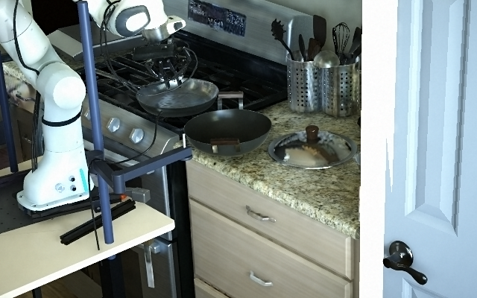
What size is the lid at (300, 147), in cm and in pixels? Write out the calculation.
True span ≈ 26.8 cm
Edge pixels: (268, 147), (357, 147)
Span in pixels = 357 - 268 = 89 px
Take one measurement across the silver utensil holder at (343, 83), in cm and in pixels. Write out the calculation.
True span ≈ 11.8 cm
Edge pixels: (322, 84), (359, 85)
Span in pixels = √((359 - 322)² + (85 - 84)²) = 37 px
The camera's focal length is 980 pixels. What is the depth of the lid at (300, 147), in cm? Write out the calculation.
Distance = focal length × true span / span in pixels = 980 × 26.8 / 89 = 295.1 cm
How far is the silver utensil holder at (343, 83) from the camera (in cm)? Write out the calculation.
Distance = focal length × true span / span in pixels = 980 × 11.8 / 37 = 312.5 cm
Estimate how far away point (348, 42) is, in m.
3.255
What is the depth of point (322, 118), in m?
3.151
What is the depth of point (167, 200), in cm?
307.8
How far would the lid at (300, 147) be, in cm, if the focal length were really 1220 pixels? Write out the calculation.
Distance = focal length × true span / span in pixels = 1220 × 26.8 / 89 = 367.4 cm
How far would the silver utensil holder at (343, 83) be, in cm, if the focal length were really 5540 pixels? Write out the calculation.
Distance = focal length × true span / span in pixels = 5540 × 11.8 / 37 = 1766.8 cm
